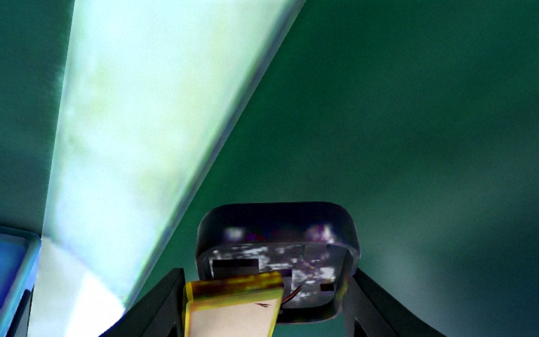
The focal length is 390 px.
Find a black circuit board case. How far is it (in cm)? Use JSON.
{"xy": [266, 260], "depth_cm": 10.4}
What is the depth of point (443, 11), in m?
0.094
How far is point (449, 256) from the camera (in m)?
0.180
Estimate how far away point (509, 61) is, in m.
0.105
